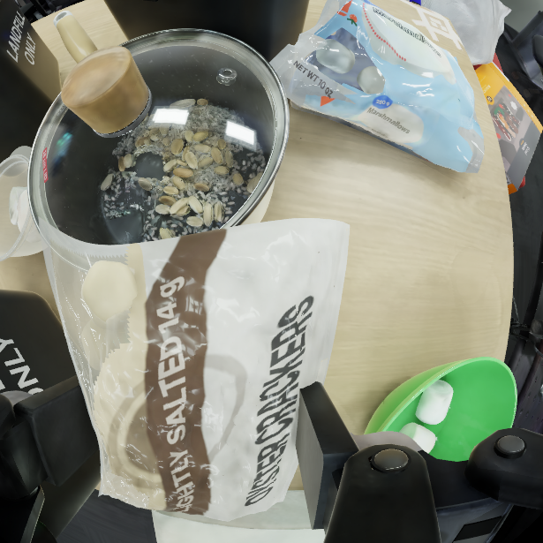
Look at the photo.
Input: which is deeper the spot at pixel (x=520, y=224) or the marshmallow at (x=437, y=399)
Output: the spot at pixel (x=520, y=224)
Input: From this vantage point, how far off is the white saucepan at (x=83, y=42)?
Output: 12.4 cm
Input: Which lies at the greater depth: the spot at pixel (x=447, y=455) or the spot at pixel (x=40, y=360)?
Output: the spot at pixel (x=447, y=455)
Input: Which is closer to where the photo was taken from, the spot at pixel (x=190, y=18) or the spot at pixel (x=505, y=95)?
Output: the spot at pixel (x=190, y=18)
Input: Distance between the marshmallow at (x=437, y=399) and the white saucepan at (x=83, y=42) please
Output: 43.1 cm
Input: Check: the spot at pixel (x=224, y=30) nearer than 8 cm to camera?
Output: no
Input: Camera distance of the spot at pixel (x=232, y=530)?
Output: 14.0 cm
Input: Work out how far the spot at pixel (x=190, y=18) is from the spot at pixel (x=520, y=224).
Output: 169.3 cm
